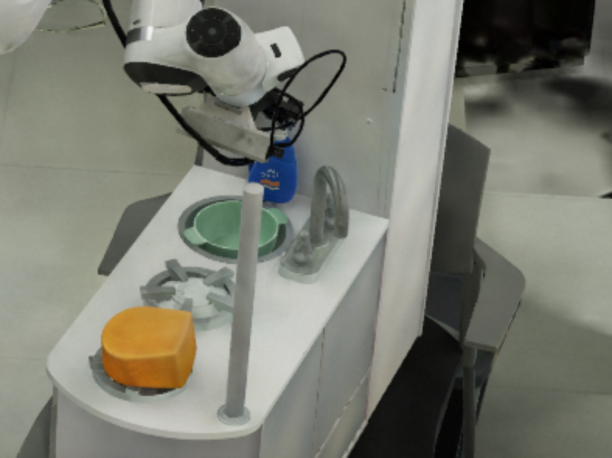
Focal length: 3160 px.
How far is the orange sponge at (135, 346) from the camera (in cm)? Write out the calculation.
True size: about 13.0 cm
Opposite edges: (100, 346), (196, 346)
Size in the image = 196 - 100 = 96 px
Depth = focal length * true size / size in the image = 3160 * 13.0 / 96 = 427.9 cm
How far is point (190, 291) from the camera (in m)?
4.286
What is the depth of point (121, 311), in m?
4.149
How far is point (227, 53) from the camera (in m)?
4.096
